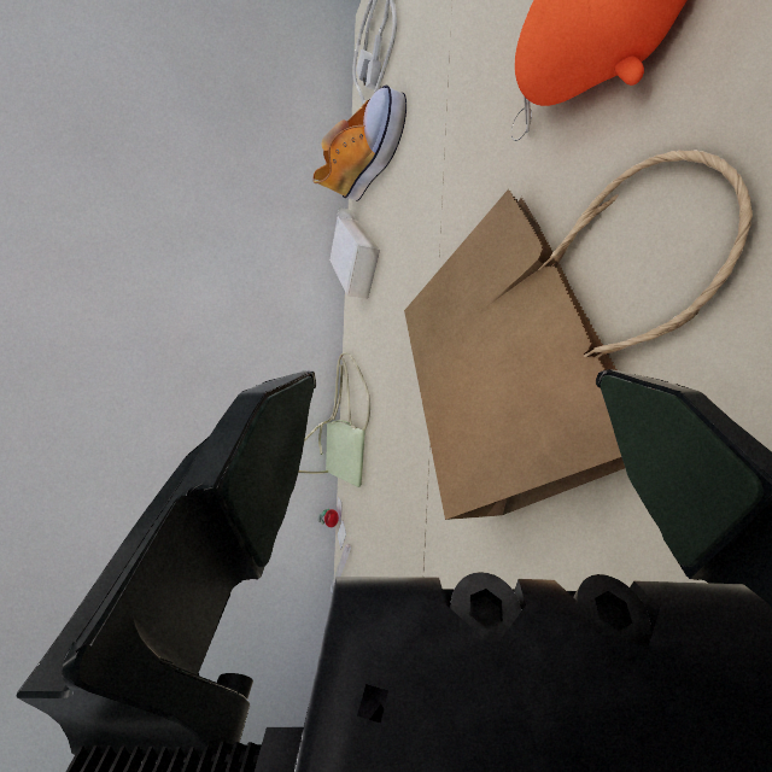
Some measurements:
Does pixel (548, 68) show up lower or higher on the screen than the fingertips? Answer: higher
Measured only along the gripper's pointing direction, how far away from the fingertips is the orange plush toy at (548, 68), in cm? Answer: 20.9 cm
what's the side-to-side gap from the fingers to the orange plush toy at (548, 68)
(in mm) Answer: right by 65 mm
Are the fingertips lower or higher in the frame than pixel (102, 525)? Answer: higher
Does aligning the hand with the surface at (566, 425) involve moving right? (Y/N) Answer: Y
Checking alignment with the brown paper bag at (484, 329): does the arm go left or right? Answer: right
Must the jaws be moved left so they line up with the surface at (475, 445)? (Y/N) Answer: N
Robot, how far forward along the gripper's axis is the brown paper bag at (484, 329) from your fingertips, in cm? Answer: 16.4 cm
